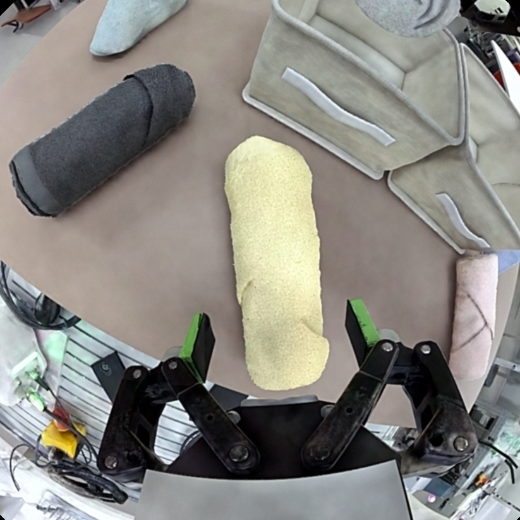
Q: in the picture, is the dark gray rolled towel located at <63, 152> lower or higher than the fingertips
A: Higher.
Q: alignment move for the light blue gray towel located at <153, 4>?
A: 16.3cm to the left and 32.9cm up.
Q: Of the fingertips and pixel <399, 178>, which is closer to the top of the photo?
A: Pixel <399, 178>.
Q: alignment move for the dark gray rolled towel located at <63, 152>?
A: 18.8cm to the left and 11.4cm up.
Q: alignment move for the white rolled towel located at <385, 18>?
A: 7.8cm to the right and 21.1cm up.
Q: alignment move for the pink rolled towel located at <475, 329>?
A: 33.5cm to the right and 12.9cm down.
